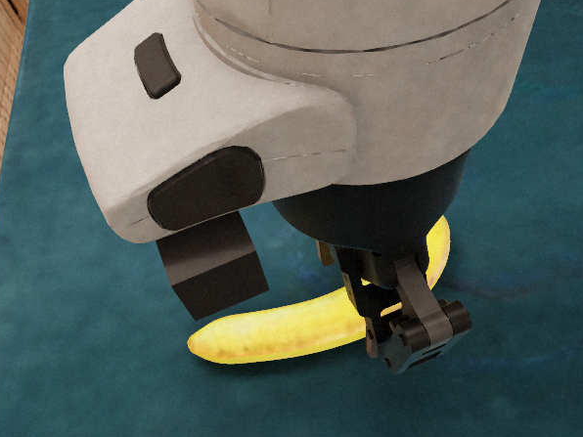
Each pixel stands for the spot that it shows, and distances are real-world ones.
Give an estimate of the distance between the point at (x=125, y=119) and the point at (x=85, y=339).
Answer: 260 mm
Give an estimate of the distance between the point at (x=563, y=296) and the yellow banana seen at (x=316, y=332).
Answer: 156 mm
Give an estimate of the distance between the point at (x=5, y=124) and the point at (x=444, y=300).
Answer: 957 mm
Give an estimate of the distance between the point at (x=298, y=337) and the point at (x=448, y=12).
Answer: 230 mm
For the point at (x=444, y=300) and the yellow banana seen at (x=316, y=332), which is farther from the camera?
Answer: the yellow banana seen at (x=316, y=332)
Estimate the distance between the camera and the point at (x=563, y=296).
Answer: 341 mm
Can you tell how far the point at (x=125, y=119) is from the camera?
Answer: 141 mm
What's the camera's distance to the point at (x=298, y=337)?
Answer: 312 mm
